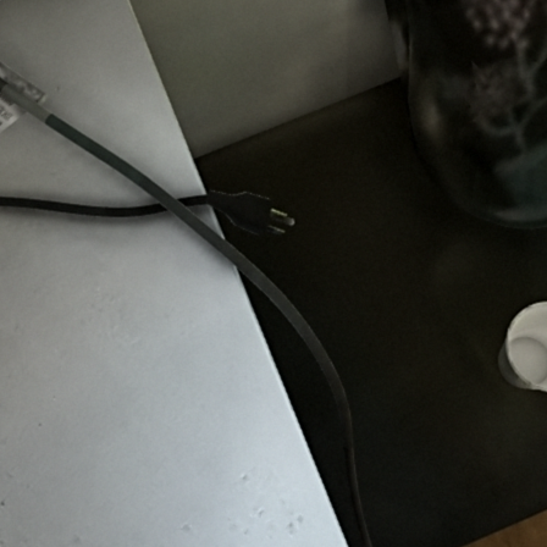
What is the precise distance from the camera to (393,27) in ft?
2.429

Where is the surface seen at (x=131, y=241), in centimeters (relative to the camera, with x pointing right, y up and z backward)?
(-9.3, 2.1, -49.1)

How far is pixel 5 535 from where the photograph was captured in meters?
0.451

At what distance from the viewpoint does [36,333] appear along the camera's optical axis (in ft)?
1.578

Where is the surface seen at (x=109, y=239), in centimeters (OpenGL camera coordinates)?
(-10.8, 2.2, -49.3)

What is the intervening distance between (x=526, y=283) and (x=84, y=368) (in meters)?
0.555

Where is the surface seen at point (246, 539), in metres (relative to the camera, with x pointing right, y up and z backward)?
(-0.016, -0.158, -0.438)

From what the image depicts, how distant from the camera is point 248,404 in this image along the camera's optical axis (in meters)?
0.457

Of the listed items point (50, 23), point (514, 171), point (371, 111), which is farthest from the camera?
point (371, 111)

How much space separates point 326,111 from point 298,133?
46 mm

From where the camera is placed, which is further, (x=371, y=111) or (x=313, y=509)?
(x=371, y=111)

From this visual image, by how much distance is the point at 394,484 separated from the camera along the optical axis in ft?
2.646

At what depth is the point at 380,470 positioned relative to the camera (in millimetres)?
811

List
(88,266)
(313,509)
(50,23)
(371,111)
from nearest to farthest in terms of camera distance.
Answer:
(313,509)
(88,266)
(50,23)
(371,111)

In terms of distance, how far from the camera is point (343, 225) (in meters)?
0.883

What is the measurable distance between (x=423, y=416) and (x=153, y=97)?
18.96 inches

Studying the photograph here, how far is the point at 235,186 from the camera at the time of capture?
0.916 meters

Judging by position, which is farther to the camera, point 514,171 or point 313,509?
point 514,171

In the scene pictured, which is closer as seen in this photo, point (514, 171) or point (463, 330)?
point (514, 171)

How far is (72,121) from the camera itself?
51.7cm

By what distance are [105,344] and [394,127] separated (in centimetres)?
55.5

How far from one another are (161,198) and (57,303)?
0.319ft

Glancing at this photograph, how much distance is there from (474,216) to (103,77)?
501 millimetres
